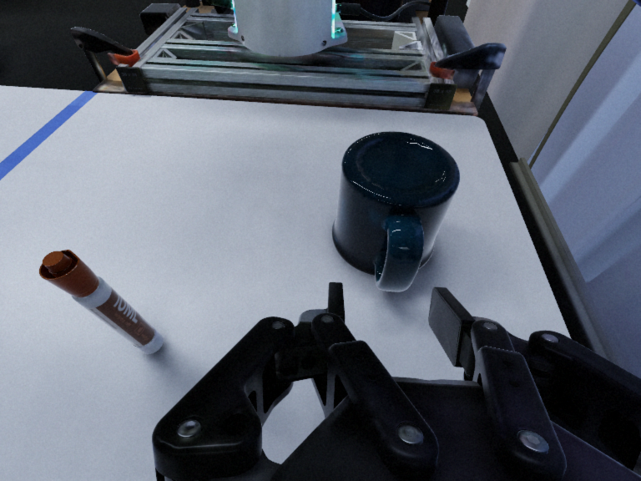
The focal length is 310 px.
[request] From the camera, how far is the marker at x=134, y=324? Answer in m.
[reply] The range from the camera to the marker at x=134, y=324 is 0.214 m.
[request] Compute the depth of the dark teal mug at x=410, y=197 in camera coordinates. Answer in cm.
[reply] The dark teal mug at x=410, y=197 lies at roughly 22.7 cm from the camera.
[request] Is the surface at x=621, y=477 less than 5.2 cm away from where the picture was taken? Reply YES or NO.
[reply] NO.
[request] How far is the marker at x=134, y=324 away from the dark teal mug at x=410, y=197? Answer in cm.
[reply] A straight line from the marker at x=134, y=324 to the dark teal mug at x=410, y=197 would be 21.3 cm long.
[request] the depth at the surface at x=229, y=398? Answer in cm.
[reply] Seen from the camera, the surface at x=229, y=398 lies at a depth of 7.9 cm.
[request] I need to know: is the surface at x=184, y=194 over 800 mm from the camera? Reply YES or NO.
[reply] NO.
